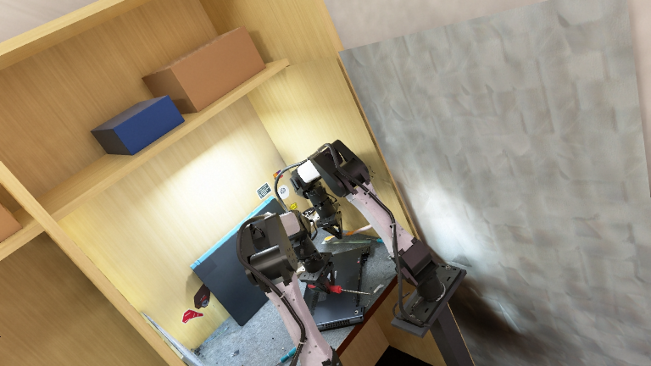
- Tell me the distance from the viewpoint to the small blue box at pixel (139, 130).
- 974 mm.
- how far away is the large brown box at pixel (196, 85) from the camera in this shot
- 1053 mm.
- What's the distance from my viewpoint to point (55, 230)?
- 680 mm.
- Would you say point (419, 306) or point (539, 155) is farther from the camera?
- Point (419, 306).
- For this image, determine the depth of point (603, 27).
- 643 mm.
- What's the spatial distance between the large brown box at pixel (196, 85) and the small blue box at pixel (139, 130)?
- 177 mm.
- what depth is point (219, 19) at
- 1265 mm.
